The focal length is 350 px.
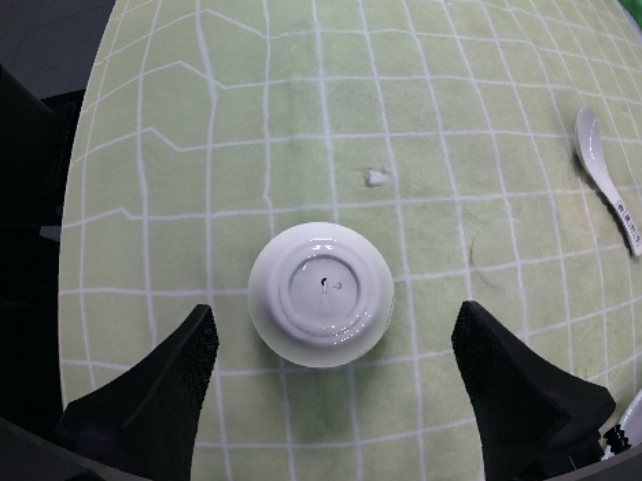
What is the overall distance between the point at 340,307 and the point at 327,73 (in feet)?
0.573

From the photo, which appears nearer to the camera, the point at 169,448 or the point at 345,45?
the point at 169,448

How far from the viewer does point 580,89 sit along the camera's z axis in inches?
9.28

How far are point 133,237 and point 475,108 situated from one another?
251mm

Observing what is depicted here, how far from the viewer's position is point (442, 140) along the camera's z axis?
21.9 cm

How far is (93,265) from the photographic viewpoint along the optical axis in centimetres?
19.7

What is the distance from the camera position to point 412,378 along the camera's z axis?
0.621ft

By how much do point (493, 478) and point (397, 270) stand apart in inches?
5.12

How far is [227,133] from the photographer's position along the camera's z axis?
0.710 ft

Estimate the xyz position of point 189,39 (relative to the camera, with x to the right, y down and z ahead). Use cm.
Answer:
(-10.5, -16.0, 23.2)

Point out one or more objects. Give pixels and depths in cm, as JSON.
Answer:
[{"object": "white cup", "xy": [312, 289], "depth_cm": 12.7}, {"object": "white spoon", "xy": [589, 159], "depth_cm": 22.0}]

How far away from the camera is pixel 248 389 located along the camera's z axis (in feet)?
0.614

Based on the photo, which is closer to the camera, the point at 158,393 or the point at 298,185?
the point at 158,393

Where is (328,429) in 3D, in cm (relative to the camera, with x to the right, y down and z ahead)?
(0.4, 10.9, 18.1)

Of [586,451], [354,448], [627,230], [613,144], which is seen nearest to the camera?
[586,451]

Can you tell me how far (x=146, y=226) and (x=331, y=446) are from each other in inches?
6.85

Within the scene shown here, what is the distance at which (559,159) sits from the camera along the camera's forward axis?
0.220m

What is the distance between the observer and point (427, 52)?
0.231 meters
